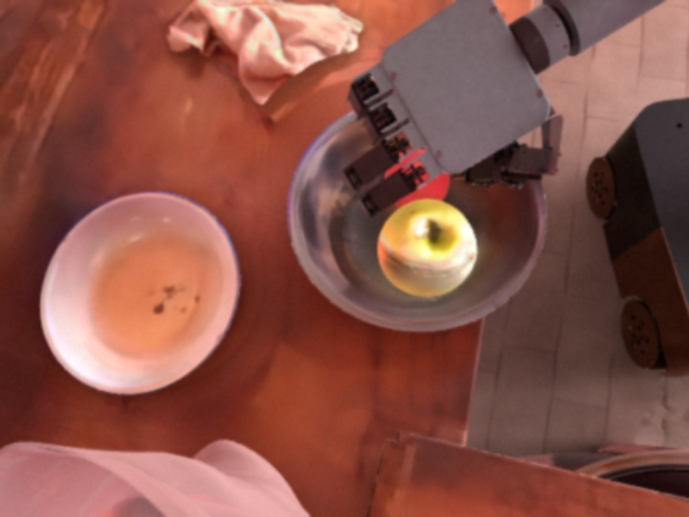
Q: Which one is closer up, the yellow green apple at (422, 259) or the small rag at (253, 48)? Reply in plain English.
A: The yellow green apple is in front.
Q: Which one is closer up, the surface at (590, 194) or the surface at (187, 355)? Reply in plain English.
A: The surface at (187, 355) is in front.
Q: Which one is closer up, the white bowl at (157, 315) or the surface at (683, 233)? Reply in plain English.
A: The white bowl at (157, 315) is in front.
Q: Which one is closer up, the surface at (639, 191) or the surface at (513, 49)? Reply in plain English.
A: The surface at (513, 49) is in front.
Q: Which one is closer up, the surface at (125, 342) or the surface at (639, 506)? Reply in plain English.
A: The surface at (639, 506) is in front.
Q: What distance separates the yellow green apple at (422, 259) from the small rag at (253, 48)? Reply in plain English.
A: Around 32.3 cm.
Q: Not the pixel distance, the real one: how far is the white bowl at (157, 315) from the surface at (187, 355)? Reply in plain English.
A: About 5.9 cm apart.
